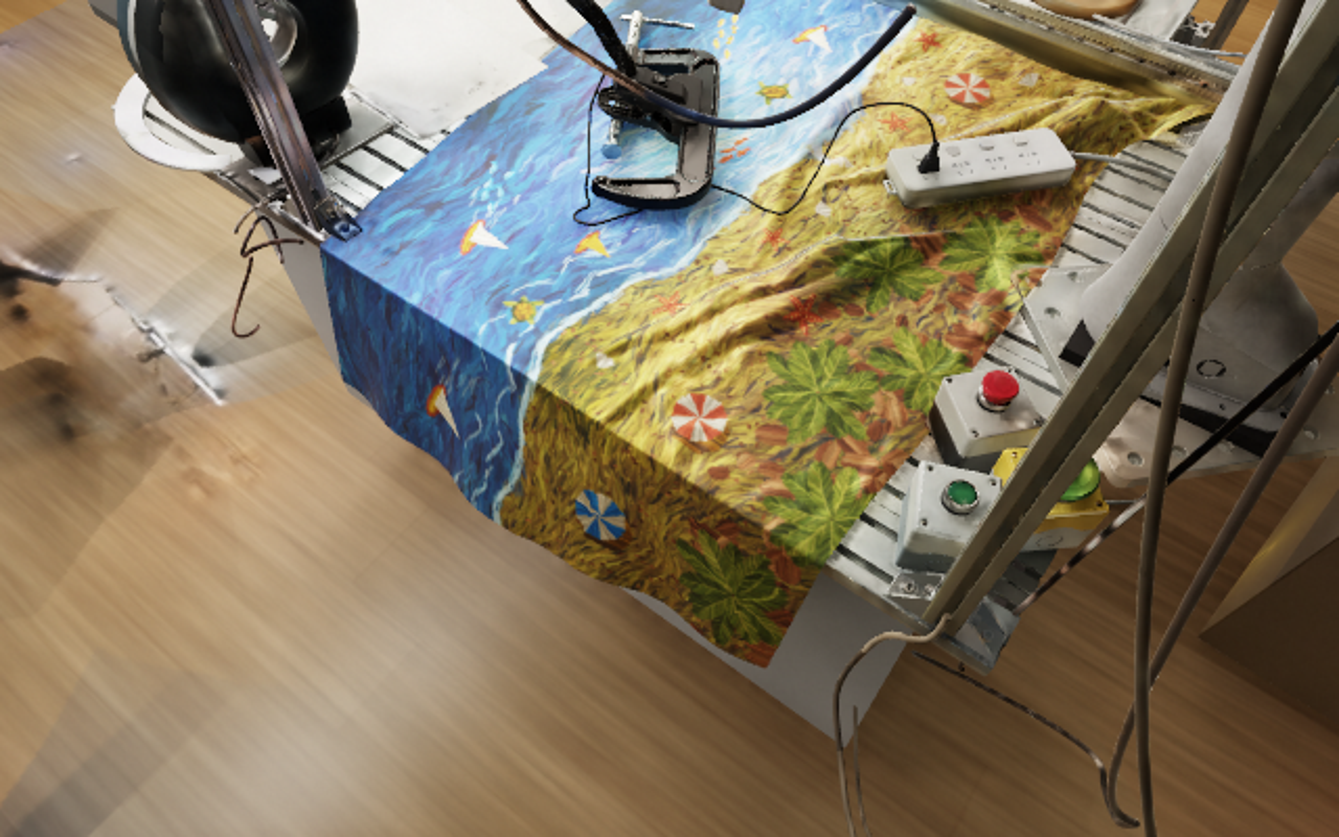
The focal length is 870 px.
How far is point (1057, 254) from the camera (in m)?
0.981
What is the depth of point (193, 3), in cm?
86.0
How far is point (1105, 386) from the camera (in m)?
0.465
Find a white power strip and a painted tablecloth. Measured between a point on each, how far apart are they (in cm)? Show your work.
White power strip: at (969, 157), depth: about 102.3 cm
Painted tablecloth: at (559, 386), depth: about 86.8 cm
Gap in the image plane: about 53.5 cm
Depth gap = 102.3 - 86.8 = 15.5 cm
Distance = sqrt(gap in the image plane^2 + depth gap^2) = sqrt(53.5^2 + 15.5^2) = 55.7 cm
